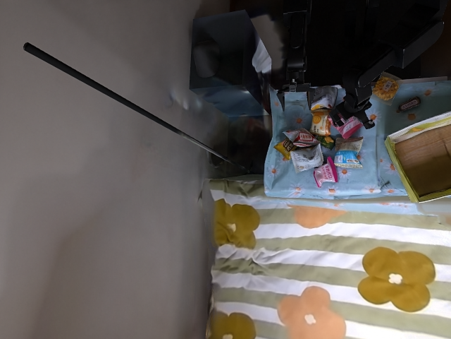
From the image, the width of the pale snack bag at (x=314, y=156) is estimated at 8 centimetres.
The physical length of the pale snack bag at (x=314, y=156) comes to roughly 12 centimetres.
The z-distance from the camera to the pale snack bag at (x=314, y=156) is 120 centimetres.
